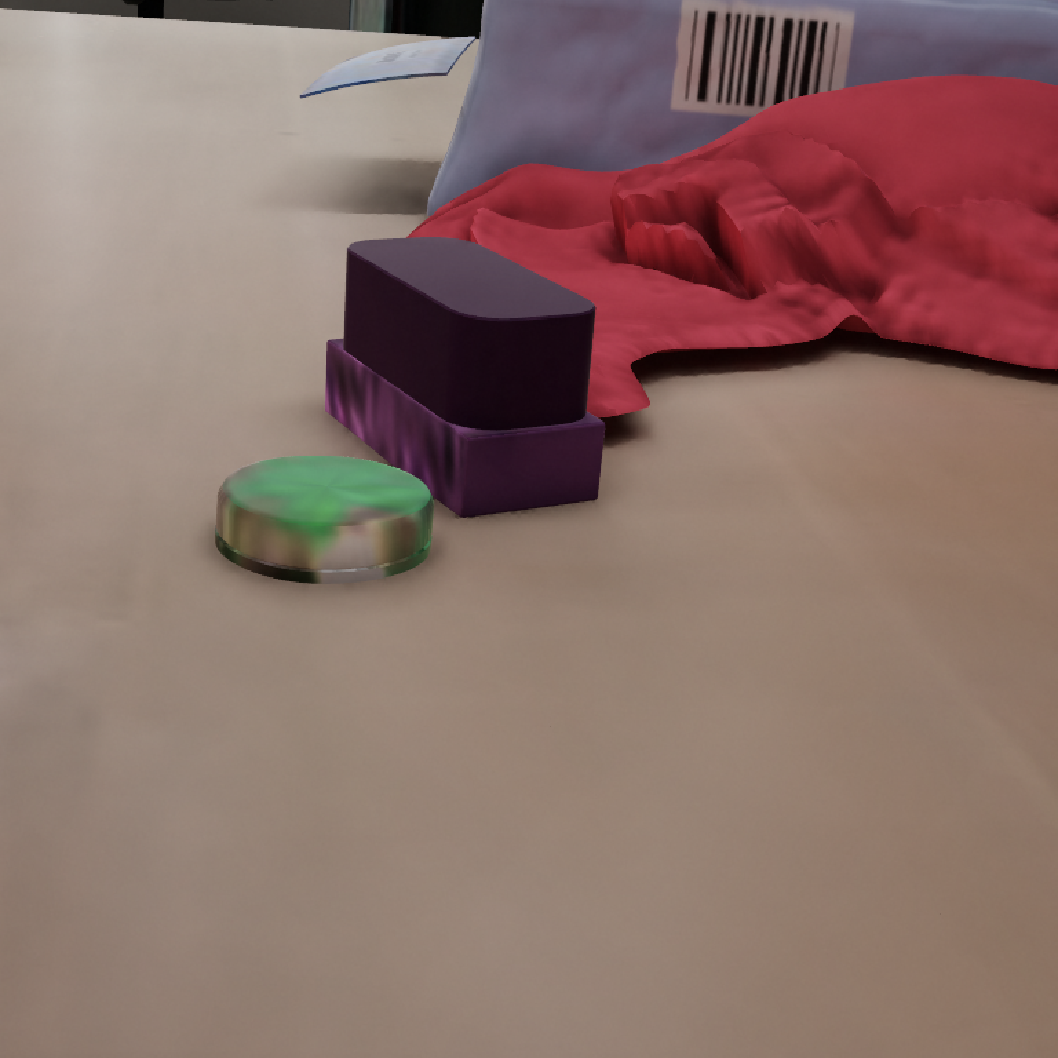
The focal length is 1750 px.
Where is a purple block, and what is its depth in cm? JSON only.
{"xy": [413, 369], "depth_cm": 32.6}
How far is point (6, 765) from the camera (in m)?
0.225
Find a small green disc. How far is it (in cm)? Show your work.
Location: (298, 531)
Edges: (216, 520), (432, 520)
Size in the image = 432 - 216 = 216 px
True size ~ 3.6 cm
Distance from the camera = focal length * true size / size in the image = 1750 * 3.6 / 216 = 29.2 cm
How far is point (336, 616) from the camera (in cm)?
27.4
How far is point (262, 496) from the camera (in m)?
0.291
